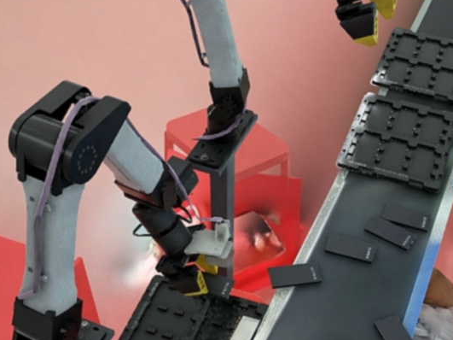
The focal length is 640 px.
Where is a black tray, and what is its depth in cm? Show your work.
Pixel: (409, 129)
Edge pixels: (349, 129), (449, 154)
Span in the image = √((449 − 349)² + (154 − 129)²) = 103 px
True span ≈ 22.1 cm
Distance = focal length × true span / span in the image = 640 × 22.1 / 103 = 137.3 cm
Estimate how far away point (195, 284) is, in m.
1.105
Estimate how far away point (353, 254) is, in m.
1.178
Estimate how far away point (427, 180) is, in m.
1.315
